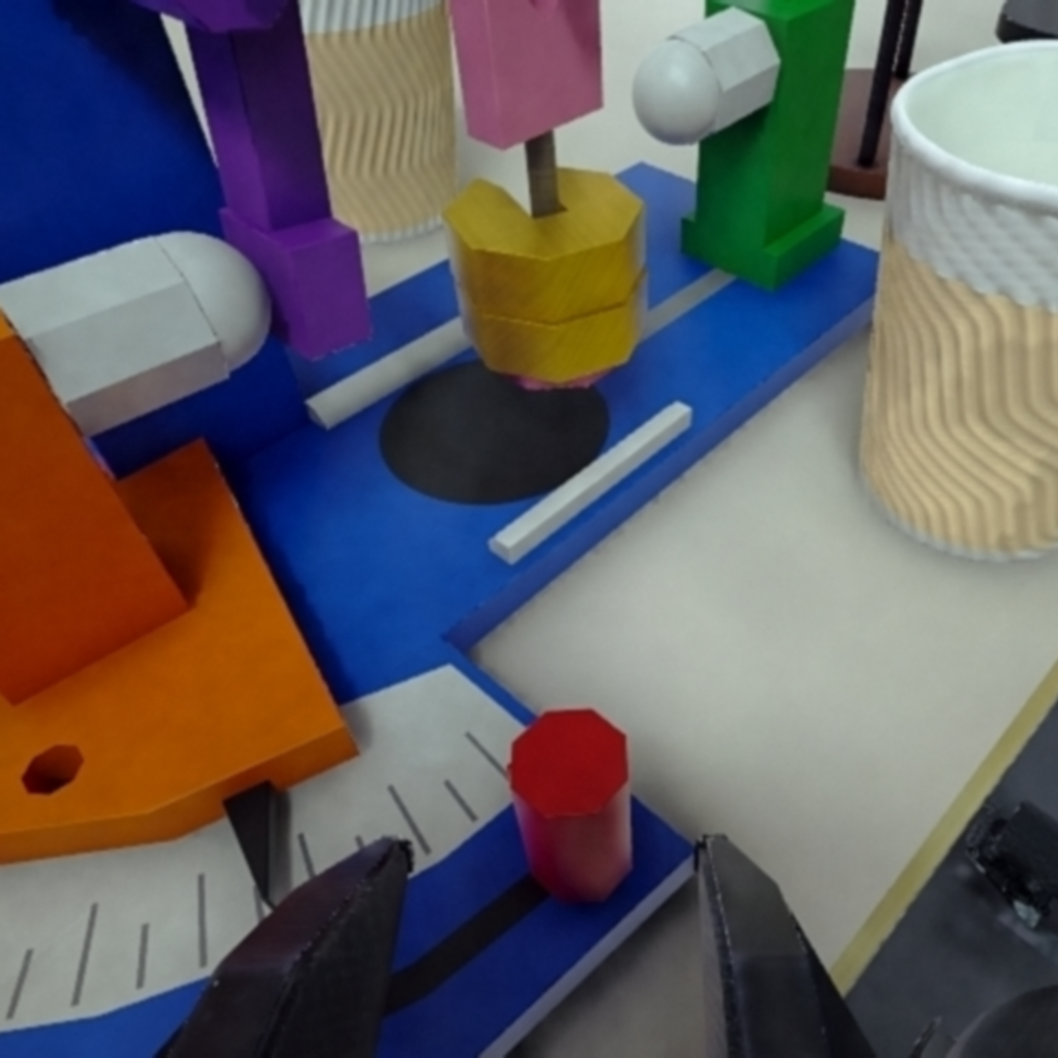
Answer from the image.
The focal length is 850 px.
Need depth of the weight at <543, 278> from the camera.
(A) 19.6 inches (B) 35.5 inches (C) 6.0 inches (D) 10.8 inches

(C)

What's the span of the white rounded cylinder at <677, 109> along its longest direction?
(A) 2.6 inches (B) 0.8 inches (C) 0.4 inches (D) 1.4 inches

(D)

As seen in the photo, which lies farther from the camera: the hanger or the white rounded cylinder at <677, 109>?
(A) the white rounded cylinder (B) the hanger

(A)

